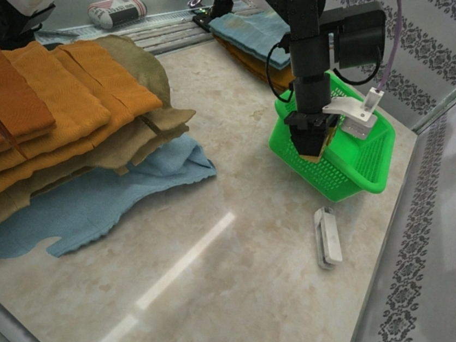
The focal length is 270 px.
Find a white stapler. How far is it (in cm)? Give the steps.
Pixel: (325, 247)
Edge pixels: (325, 206), (331, 269)
Size in the image = √((331 − 325)² + (269 − 206)²) = 63 px
Actual size ≈ 12.5 cm
Depth = focal length × actual size ÷ size in the image = 270 × 12.5 ÷ 63 = 53.6 cm
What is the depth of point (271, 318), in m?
0.416
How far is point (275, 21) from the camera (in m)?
0.820
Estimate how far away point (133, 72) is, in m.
0.407
